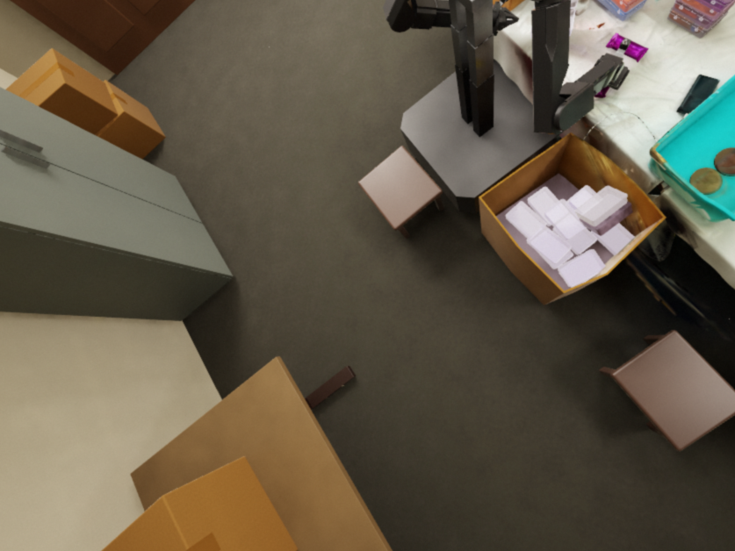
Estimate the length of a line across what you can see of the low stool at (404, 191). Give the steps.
Actual span: about 29.5 cm
Opposite edges: (380, 211), (427, 173)
Span in pixels = sqrt((427 - 380)^2 + (211 - 173)^2) = 60 px
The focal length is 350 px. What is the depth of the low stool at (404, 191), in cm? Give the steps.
Distance from the camera = focal length * actual span / span in pixels = 350 * 29.5 / 60 = 172.1 cm
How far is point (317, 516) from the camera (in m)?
1.14
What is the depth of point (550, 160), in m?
1.46
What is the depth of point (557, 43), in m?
0.95
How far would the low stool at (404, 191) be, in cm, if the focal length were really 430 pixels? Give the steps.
Distance from the camera = focal length * actual span / span in pixels = 430 * 29.5 / 60 = 211.4 cm
